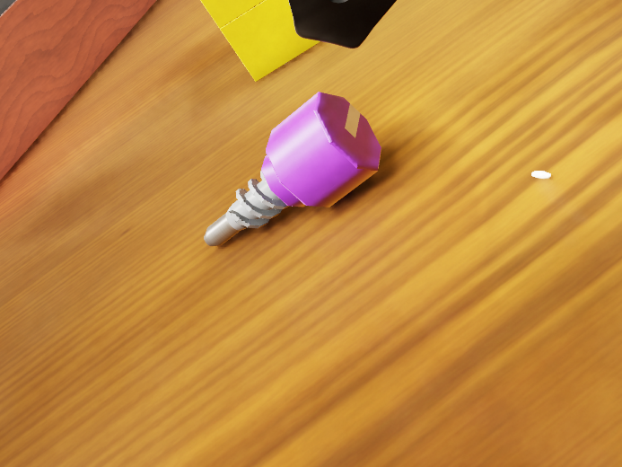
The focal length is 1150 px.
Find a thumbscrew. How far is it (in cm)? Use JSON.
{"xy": [302, 176], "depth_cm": 29.7}
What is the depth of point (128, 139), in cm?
44.6
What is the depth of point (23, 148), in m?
0.502
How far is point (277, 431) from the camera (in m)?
0.245
